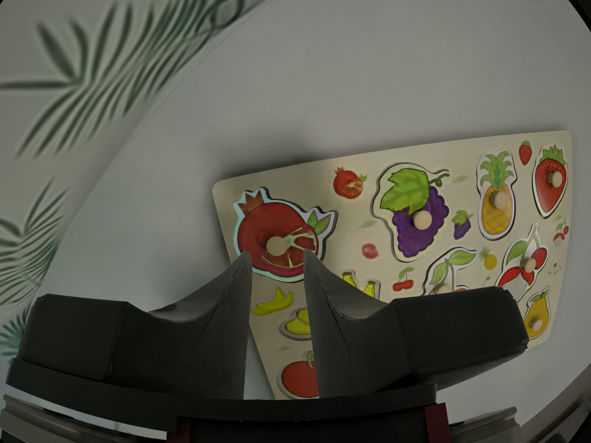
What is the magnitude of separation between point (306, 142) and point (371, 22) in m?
0.096

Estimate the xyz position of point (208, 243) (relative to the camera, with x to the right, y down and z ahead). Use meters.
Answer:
(-0.062, 0.015, 0.206)

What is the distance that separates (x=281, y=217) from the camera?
0.629ft

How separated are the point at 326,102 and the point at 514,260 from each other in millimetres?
196

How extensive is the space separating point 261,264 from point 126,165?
12.2cm

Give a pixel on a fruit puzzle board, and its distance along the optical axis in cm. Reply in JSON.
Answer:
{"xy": [340, 180], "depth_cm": 18.6}

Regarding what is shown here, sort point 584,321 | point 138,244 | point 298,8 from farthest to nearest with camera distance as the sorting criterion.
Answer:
point 584,321
point 138,244
point 298,8

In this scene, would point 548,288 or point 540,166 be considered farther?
point 548,288

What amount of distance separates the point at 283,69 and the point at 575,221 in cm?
29.6

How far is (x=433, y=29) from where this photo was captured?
16.4 cm

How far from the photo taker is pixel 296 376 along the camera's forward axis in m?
0.234

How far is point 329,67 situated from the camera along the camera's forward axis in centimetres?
17.5

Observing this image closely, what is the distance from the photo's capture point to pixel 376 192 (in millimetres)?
191

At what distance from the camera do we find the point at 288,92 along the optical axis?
0.179m

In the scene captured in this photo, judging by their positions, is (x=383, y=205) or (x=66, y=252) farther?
(x=66, y=252)

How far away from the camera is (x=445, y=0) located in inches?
6.19

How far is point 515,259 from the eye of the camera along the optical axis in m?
0.200

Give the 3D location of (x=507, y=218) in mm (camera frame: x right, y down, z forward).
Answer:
(164, -2, 191)
